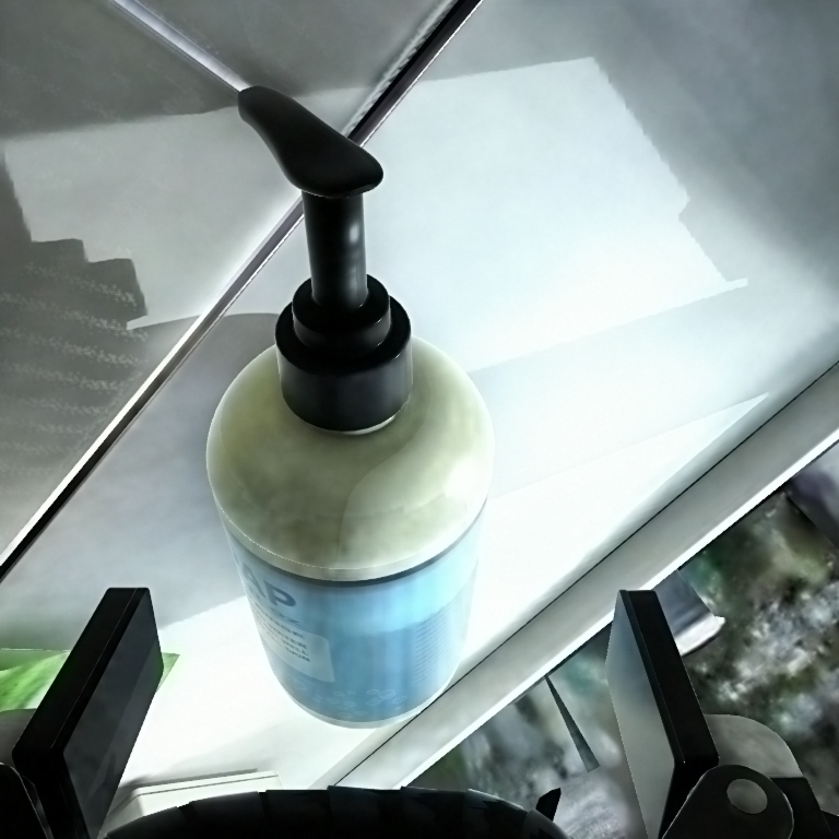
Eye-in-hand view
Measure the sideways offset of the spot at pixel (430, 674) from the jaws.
Measured left/right from the fingertips, the spot at pixel (430, 674) sits 12mm to the right.
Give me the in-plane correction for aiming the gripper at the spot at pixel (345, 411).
Pointing the fingers straight at the spot at pixel (345, 411) calls for a shift of 6mm to the left and 33mm up.
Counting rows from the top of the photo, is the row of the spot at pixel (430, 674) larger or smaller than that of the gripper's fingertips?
The row number is larger for the spot at pixel (430, 674).
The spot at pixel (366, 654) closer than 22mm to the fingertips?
no
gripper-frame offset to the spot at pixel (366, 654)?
The fingertips will meet the spot at pixel (366, 654) after a gripper-frame move of 5mm to the left, 41mm down and 21mm forward.
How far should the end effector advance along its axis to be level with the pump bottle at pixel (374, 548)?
Only counting the approach direction, the pump bottle at pixel (374, 548) is forward of the fingertip plane by 5mm.
